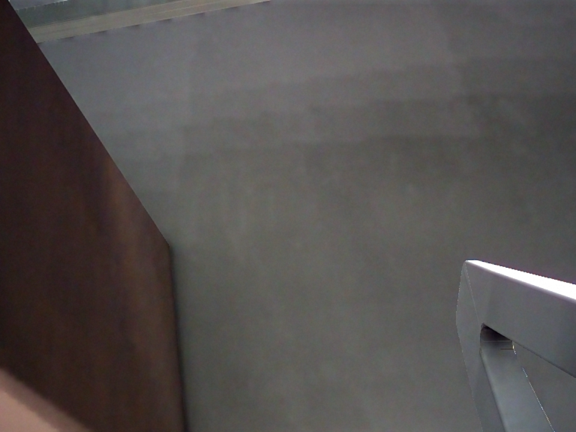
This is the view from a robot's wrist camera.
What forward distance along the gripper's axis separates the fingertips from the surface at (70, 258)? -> 36.4 cm
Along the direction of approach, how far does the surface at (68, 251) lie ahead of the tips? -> 36.4 cm
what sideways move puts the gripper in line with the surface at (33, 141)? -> 19.1 cm left
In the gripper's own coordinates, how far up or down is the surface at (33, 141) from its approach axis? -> 8.3 cm down
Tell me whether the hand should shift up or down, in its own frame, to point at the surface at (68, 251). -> down
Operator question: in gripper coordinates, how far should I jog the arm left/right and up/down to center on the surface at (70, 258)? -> 17.1 cm left, 18.4 cm down
